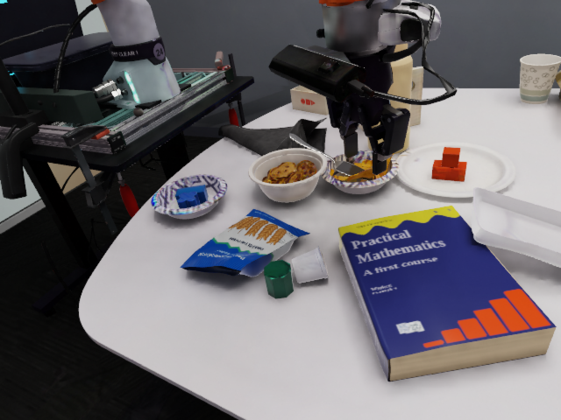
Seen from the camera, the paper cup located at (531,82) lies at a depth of 959 mm.
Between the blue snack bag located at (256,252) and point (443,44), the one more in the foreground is the blue snack bag located at (256,252).
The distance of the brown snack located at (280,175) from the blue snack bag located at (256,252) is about 237 mm.
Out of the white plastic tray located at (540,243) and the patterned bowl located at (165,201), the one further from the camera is the patterned bowl.
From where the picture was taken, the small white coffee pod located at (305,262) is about 559 mm away.
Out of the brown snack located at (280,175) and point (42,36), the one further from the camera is point (42,36).
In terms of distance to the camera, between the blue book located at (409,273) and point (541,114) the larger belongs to point (541,114).
